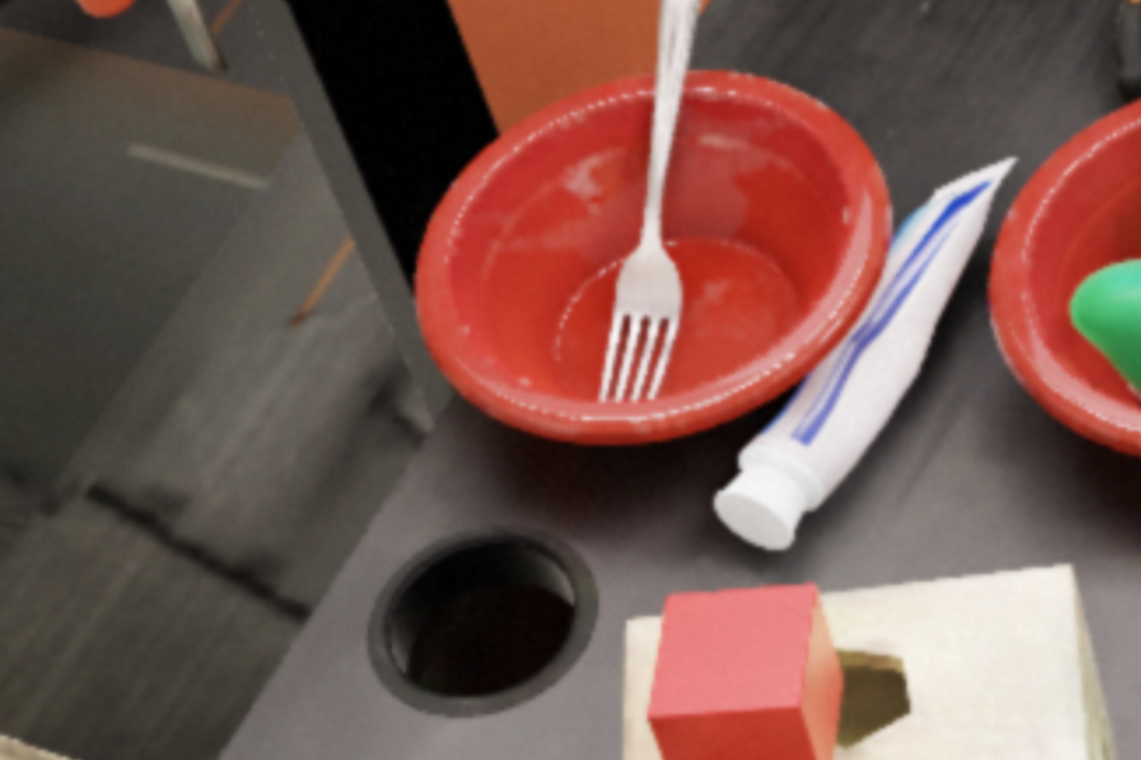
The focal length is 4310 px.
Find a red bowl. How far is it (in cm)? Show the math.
Location: (491, 320)
Edge pixels: (423, 333), (885, 179)
Apparent span = √((885 - 423)² + (333 - 179)²) = 487 px
True span ≈ 17.6 cm
Distance from the camera = focal length × true span / apparent span = 4310 × 17.6 / 487 = 155.8 cm
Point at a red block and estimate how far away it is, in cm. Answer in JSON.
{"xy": [750, 684], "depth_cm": 127.0}
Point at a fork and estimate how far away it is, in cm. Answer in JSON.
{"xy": [656, 295], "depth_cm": 161.3}
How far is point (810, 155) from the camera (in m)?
1.59
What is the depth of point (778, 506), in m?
1.52
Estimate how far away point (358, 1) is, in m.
1.94
